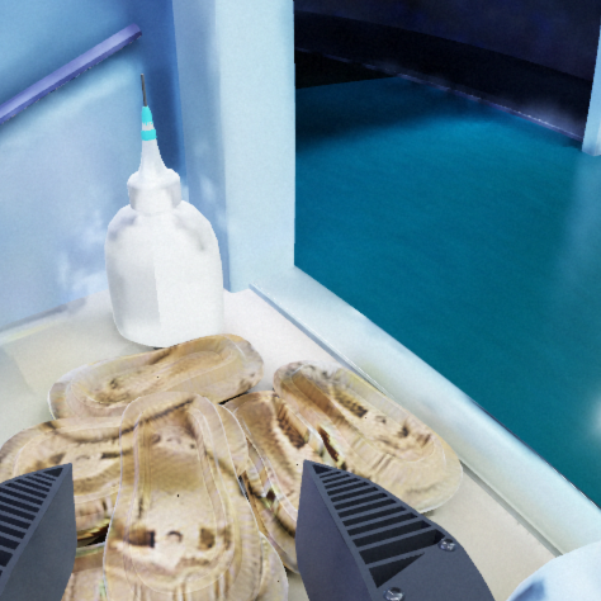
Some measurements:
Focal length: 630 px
**checking depth order, the surface at [350, 34] or the white glue bottle located at [173, 245] nearer the camera?**
The closer one is the white glue bottle located at [173, 245].

**Using depth, how far is the surface at [419, 434] from the white glue bottle located at [173, 245]?**
About 11.7 centimeters apart.

**How big is the depth gap between the surface at [484, 137] and the surface at [75, 280]?**
The surface at [484, 137] sits 26.3 centimeters further back.

**Find the distance between the surface at [419, 434] and the camera.**
The surface at [419, 434] sits about 21.5 centimeters away.

